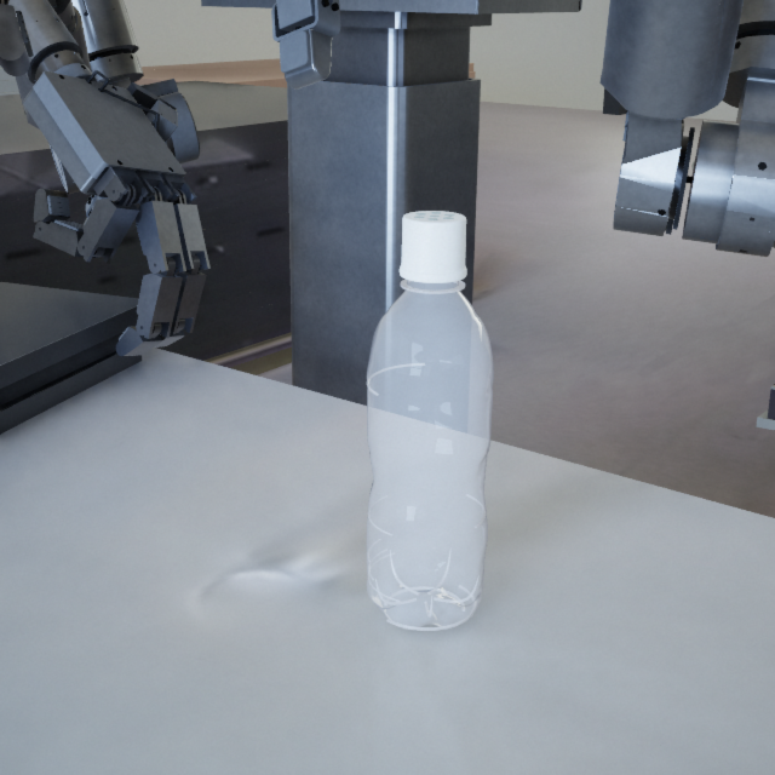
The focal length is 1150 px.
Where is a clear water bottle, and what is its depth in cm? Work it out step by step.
Position in the image: (406, 512)
Edge pixels: (430, 283), (430, 630)
Span in pixels = 630 - 283 = 347 px
True span ≈ 17.9 cm
Distance from the camera = focal length * true span / span in pixels = 1150 * 17.9 / 347 = 59.3 cm
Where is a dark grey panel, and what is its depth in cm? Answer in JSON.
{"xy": [16, 409], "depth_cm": 85.9}
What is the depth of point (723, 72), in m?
0.644
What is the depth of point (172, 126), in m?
0.983
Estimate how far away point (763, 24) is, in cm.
69.7
